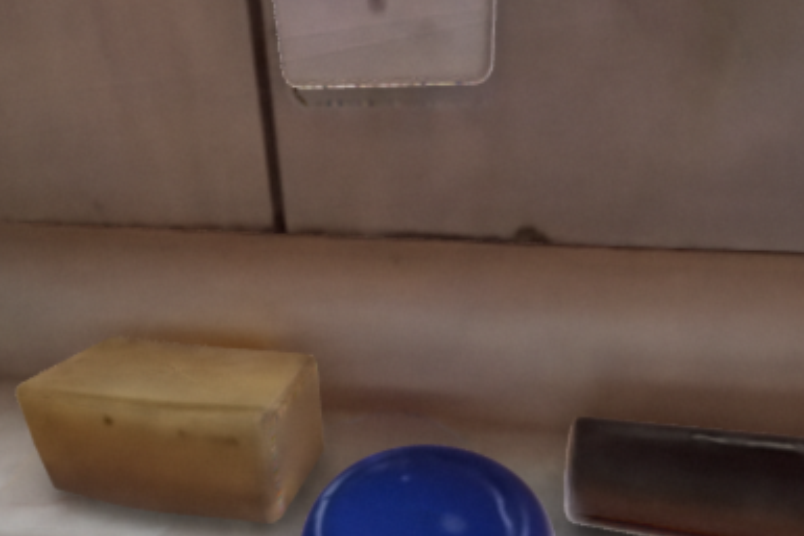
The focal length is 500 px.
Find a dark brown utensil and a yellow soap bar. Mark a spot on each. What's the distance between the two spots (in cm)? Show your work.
Dark brown utensil: at (740, 474), depth ~ 14.6 cm
Yellow soap bar: at (128, 443), depth ~ 16.5 cm
Offset across the image ~ 18.8 cm
Depth offset = 16.5 - 14.6 = 1.9 cm
Straight-line distance = sqrt(offset across the image**2 + depth offset**2) = sqrt(18.8**2 + 1.9**2) = 18.9 cm
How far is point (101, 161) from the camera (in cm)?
23.3
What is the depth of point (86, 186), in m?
0.24
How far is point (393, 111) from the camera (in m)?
0.20
